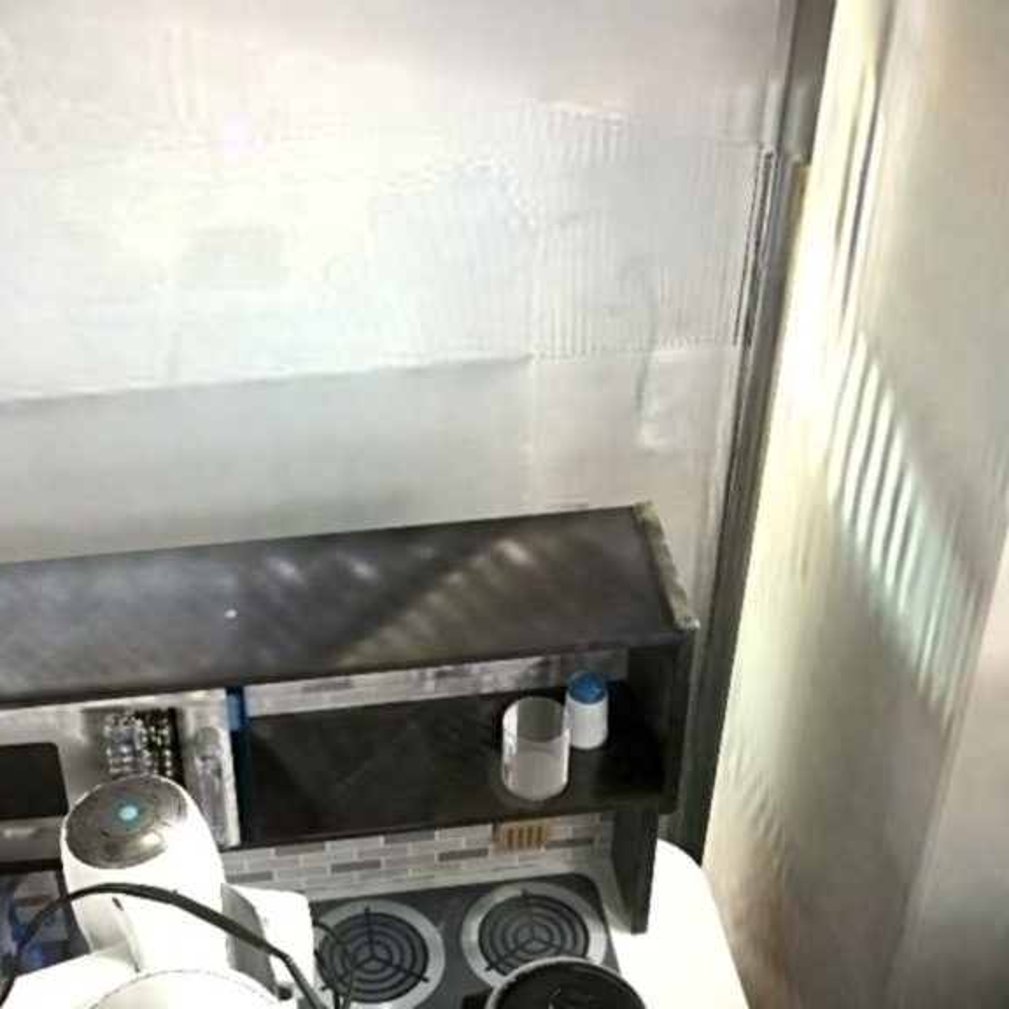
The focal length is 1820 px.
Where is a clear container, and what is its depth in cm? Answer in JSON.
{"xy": [529, 750], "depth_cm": 129.5}
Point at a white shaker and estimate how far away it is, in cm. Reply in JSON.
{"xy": [582, 727], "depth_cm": 135.1}
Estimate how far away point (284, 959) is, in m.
0.656
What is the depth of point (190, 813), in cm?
101.0
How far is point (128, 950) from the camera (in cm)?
99.3
